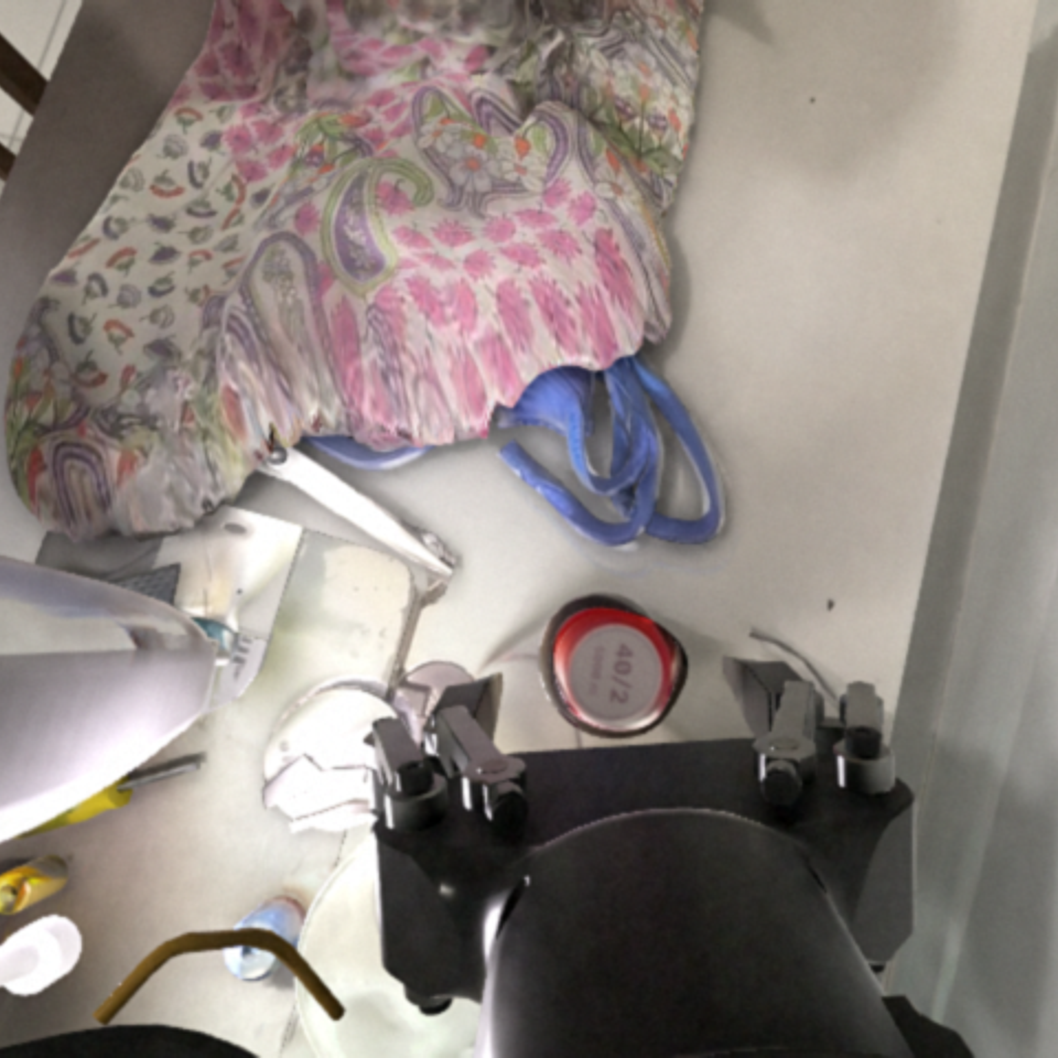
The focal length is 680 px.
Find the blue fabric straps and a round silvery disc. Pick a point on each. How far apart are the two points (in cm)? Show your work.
Blue fabric straps: pixel (635, 457), depth ≈ 32.3 cm
Round silvery disc: pixel (344, 726), depth ≈ 31.2 cm
Gap in the image plane ≈ 18.3 cm
Depth gap = 32.3 - 31.2 = 1.1 cm
Straight-line distance = √(gap in the image plane² + depth gap²) = √(18.3² + 1.1²) = 18.3 cm
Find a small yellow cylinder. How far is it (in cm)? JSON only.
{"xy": [23, 880], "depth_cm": 28.5}
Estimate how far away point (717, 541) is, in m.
0.336
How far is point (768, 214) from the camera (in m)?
0.361
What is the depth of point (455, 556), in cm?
33.1
